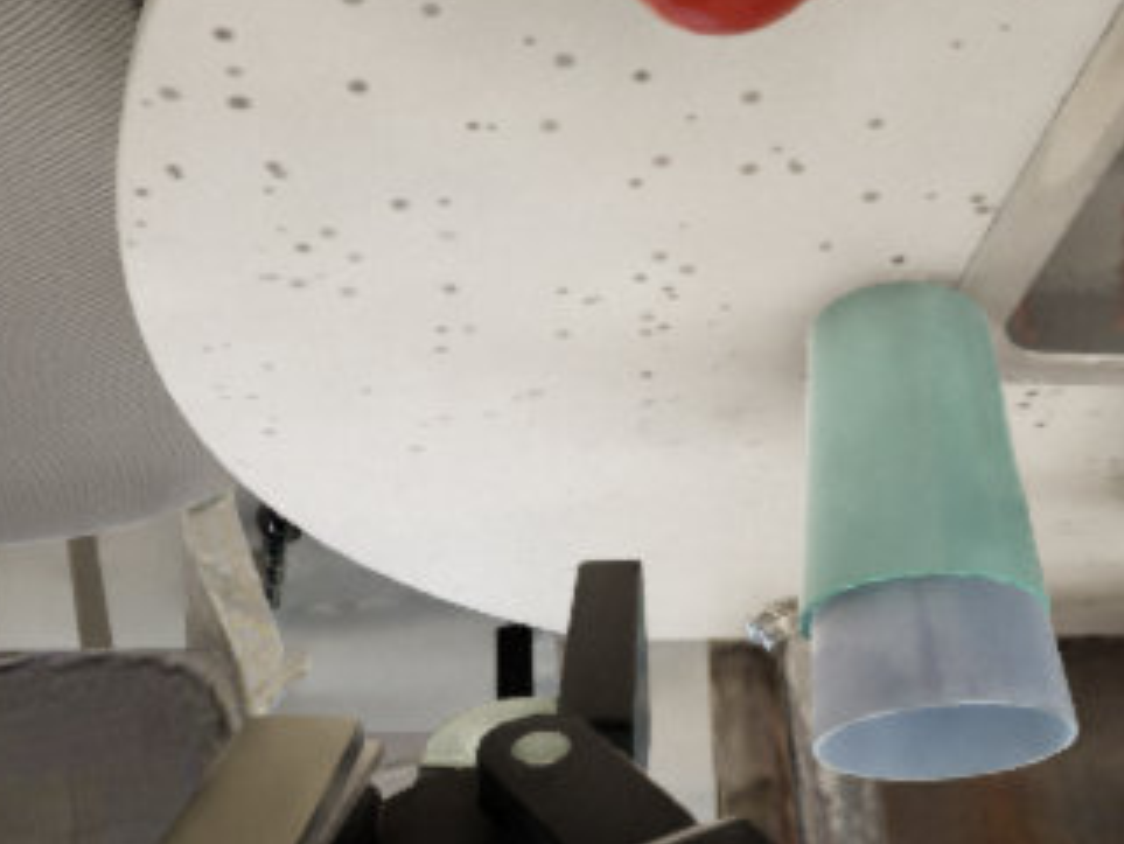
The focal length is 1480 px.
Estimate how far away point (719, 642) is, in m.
0.480
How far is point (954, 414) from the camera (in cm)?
28.2
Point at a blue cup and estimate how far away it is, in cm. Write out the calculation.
Position in the image: (901, 691)
Edge pixels: (812, 677), (1063, 677)
Apparent size = 1063 − 812 = 251 px
Physical size ≈ 4.5 cm
Depth = focal length × physical size / apparent size = 1480 × 4.5 / 251 = 26.5 cm
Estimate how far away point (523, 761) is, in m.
0.118
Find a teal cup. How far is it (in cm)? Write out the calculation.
Position in the image: (908, 481)
Edge pixels: (805, 467), (1015, 442)
Apparent size = √((1015 − 805)² + (467 − 442)²) = 211 px
Physical size ≈ 4.1 cm
Depth = focal length × physical size / apparent size = 1480 × 4.1 / 211 = 28.8 cm
